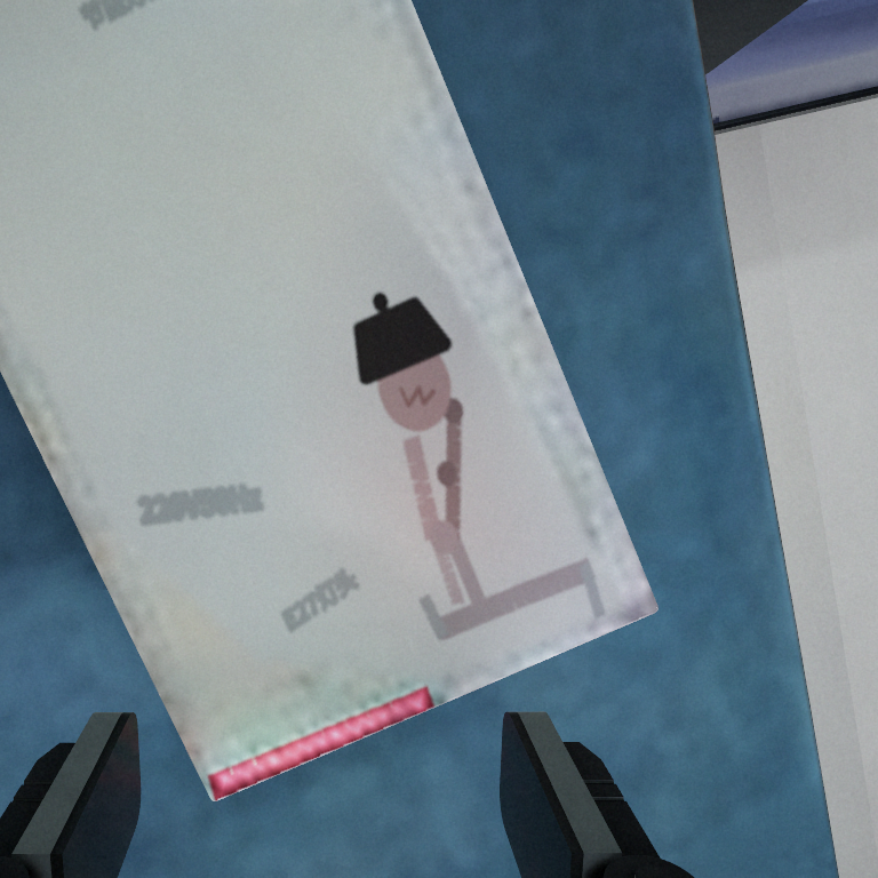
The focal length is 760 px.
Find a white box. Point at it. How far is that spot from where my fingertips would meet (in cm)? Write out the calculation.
Where the fingertips would meet: pixel (320, 759), depth ~ 13.6 cm
White box: pixel (361, 391), depth ~ 15.2 cm
Forward = object depth - fingertip depth = 15.2 - 13.6 = 1.6 cm
Right of the fingertips ~ 0.8 cm
Down from the fingertips ~ -6.7 cm
Total distance = sqrt(forward**2 + right**2 + down**2) = sqrt(1.6**2 + 0.8**2 + (-6.7)**2) = 6.9 cm
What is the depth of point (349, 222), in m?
0.149
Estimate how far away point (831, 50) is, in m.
0.607
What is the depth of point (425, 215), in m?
0.149
